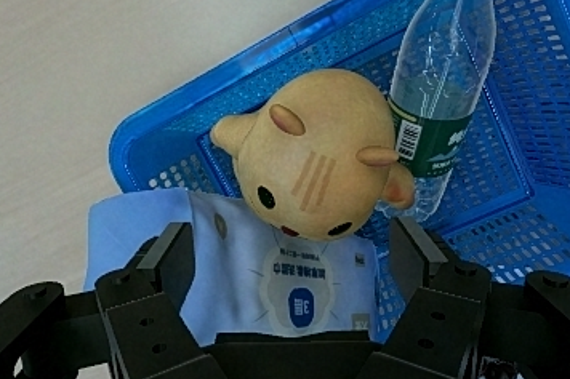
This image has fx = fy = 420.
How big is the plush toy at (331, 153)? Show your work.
Real size ≈ 9.7 cm
Edges: (245, 201), (393, 120)
Size in pixels = sqrt((393 - 245)^2 + (201 - 120)^2) = 169 px
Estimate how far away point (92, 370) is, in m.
0.512
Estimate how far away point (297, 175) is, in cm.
21.6
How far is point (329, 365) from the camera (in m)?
0.075
